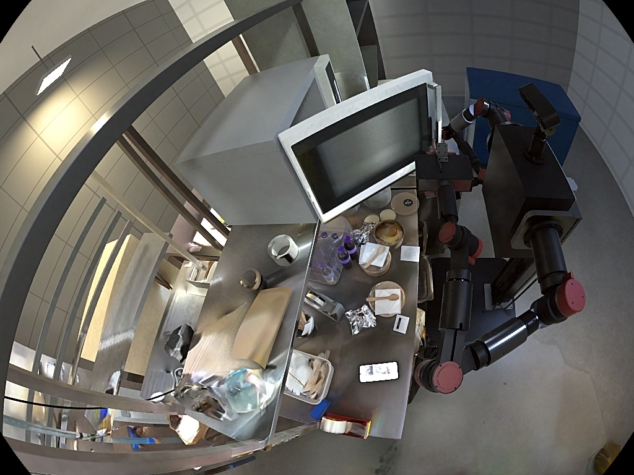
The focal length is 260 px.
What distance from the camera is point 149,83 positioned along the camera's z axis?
8.57 inches

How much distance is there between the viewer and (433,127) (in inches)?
23.78

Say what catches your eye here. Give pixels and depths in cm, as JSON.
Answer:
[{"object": "microwave oven door", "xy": [377, 138], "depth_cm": 56.0}, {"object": "folded paper bag", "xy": [262, 318], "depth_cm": 60.5}, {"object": "dark red dispenser", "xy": [356, 430], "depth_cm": 71.6}]

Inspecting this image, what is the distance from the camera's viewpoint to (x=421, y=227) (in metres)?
1.403

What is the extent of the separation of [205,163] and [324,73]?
18.23 inches

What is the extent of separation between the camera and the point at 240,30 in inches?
14.03

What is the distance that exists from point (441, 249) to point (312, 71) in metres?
1.635

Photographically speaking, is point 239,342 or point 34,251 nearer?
point 34,251

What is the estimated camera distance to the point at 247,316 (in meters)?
0.627

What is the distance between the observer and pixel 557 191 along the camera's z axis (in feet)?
1.363

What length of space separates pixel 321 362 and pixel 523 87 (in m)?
1.071

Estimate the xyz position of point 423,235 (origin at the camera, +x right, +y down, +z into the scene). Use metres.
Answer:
(0.630, -0.013, 1.423)

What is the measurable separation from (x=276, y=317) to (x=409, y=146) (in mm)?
556

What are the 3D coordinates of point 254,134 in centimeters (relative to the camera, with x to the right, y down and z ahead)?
(-13.7, -22.5, 51.7)

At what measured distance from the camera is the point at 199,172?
0.604m

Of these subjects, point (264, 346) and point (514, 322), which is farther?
point (264, 346)

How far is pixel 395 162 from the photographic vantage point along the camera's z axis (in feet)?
2.104

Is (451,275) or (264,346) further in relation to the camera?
(264,346)
